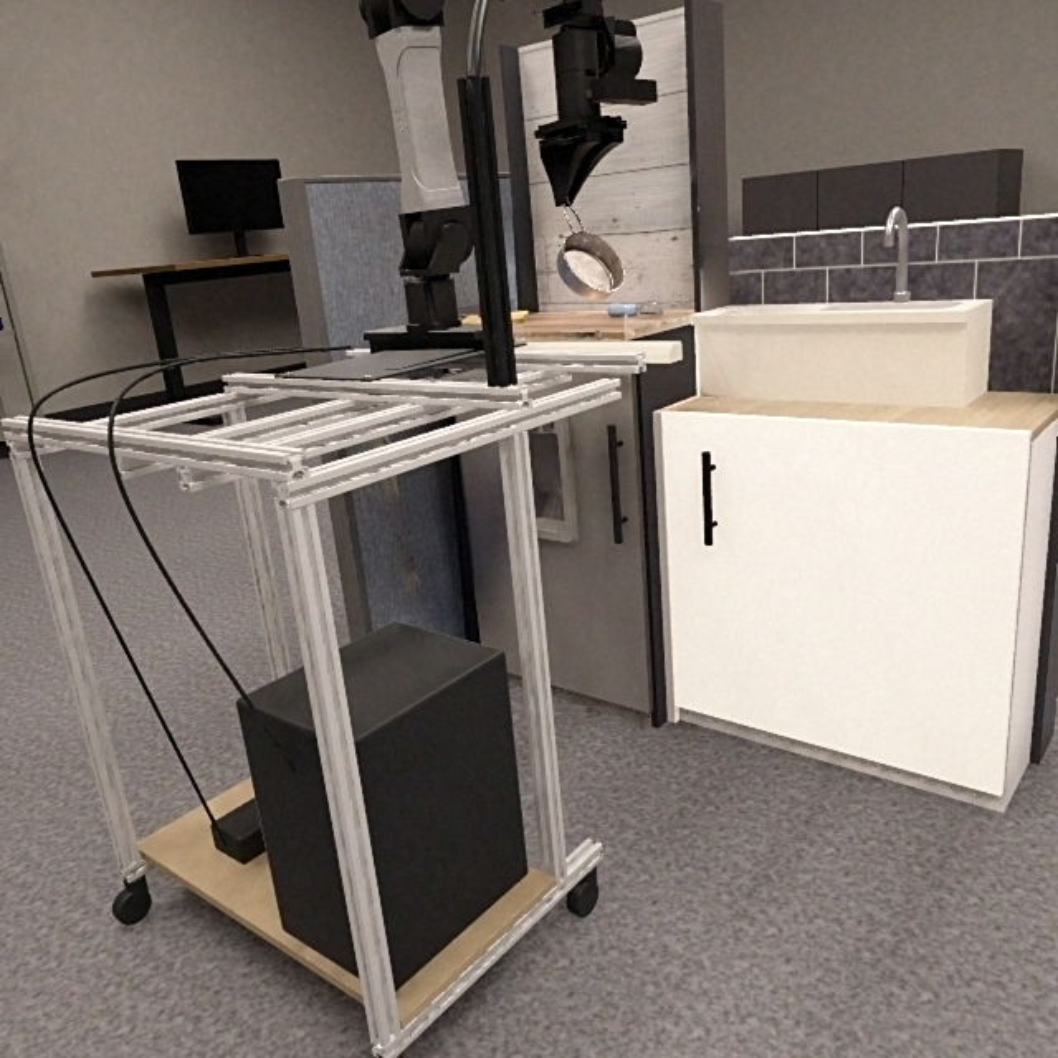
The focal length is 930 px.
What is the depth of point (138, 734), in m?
1.546
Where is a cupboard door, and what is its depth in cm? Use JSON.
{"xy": [906, 577], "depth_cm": 113.2}
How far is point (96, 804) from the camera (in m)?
1.356
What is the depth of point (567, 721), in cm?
146.3
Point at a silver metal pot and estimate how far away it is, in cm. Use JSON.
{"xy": [584, 270], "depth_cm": 127.9}
